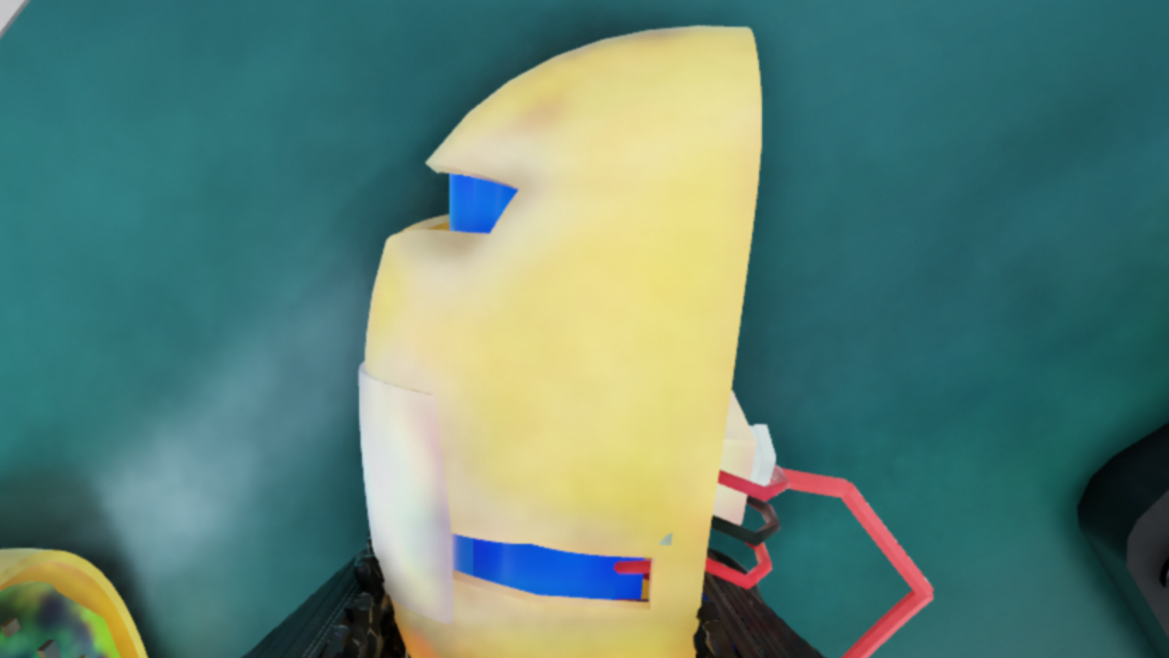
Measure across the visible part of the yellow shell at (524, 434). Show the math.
Physical span ~ 4.0 cm
Opposite edges: (362, 446), (746, 418)
Apparent span = sqrt((746 - 362)**2 + (446 - 418)**2) = 385 px
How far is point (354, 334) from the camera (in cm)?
9.4
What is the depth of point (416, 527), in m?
0.076
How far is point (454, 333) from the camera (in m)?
0.066
